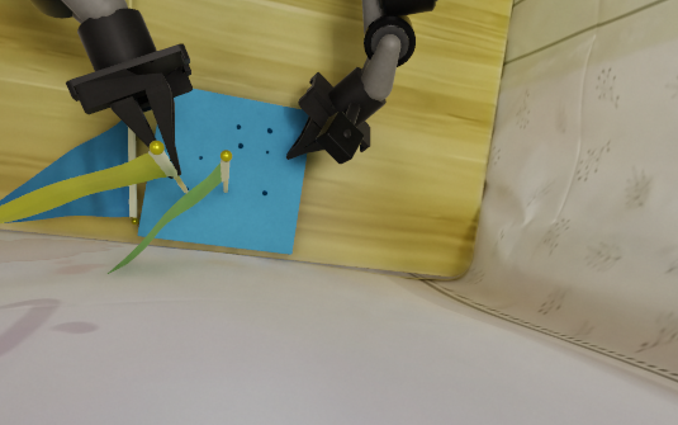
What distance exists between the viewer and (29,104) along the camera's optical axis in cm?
64.5

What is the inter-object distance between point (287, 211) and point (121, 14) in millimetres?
328

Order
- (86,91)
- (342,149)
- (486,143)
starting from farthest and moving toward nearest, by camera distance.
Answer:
(486,143)
(342,149)
(86,91)

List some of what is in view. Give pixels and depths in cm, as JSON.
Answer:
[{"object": "yellow flag", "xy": [46, 198], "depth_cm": 35.9}, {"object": "green flag", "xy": [223, 174], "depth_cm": 49.2}]

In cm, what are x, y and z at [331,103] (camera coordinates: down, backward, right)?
(-13.1, -62.4, -0.9)

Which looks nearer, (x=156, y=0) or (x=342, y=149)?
(x=342, y=149)

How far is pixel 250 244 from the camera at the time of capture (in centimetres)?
68.3

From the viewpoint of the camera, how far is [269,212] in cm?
68.9

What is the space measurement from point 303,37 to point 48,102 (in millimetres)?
343

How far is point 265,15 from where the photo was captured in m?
0.716

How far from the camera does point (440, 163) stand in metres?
0.777

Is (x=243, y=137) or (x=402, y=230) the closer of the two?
(x=243, y=137)

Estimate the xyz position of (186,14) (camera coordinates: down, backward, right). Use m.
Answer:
(-0.265, -0.691, -0.204)

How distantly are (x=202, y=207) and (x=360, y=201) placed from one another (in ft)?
0.728

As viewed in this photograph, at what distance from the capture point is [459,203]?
78.4 cm

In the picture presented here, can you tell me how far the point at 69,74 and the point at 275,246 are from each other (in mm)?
344

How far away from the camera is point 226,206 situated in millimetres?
676

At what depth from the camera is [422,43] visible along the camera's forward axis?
0.771 metres
